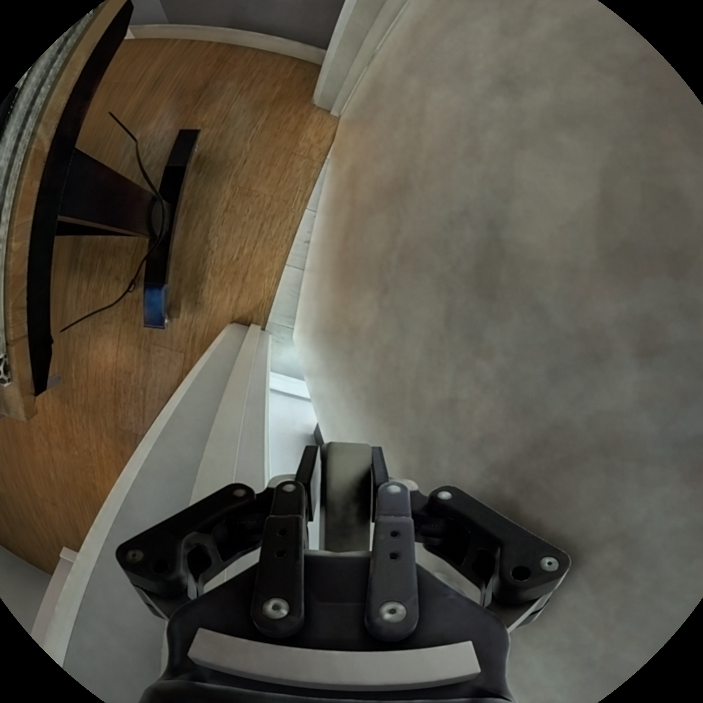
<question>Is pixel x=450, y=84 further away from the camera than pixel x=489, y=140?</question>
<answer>Yes</answer>
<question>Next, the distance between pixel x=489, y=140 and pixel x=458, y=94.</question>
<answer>Around 78 mm.</answer>
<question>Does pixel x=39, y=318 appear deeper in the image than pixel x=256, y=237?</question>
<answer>No</answer>
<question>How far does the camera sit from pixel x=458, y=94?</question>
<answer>I'd say 153 mm.</answer>
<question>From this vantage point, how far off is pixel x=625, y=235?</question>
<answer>Depth: 60 mm.</answer>
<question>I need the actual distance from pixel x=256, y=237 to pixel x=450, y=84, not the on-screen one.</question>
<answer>Somewhere around 828 mm.</answer>
